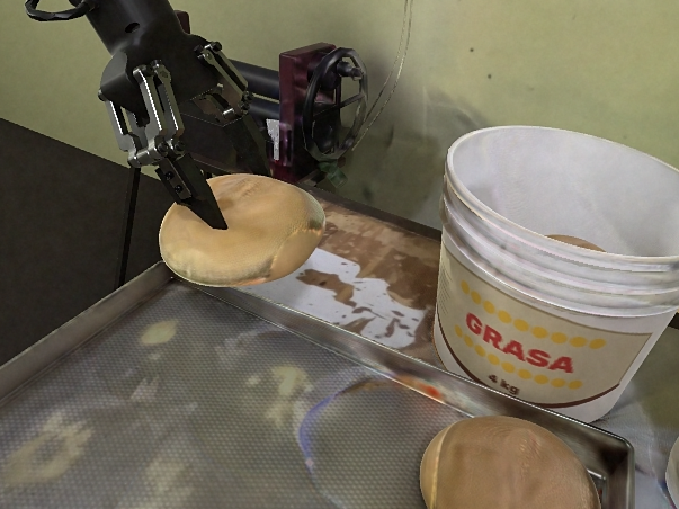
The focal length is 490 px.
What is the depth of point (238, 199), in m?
0.355
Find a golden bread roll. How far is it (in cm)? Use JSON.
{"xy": [292, 234], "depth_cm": 35.0}
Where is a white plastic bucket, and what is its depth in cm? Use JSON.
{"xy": [582, 327], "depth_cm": 33.7}
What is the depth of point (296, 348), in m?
0.454
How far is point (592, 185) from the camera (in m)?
0.485
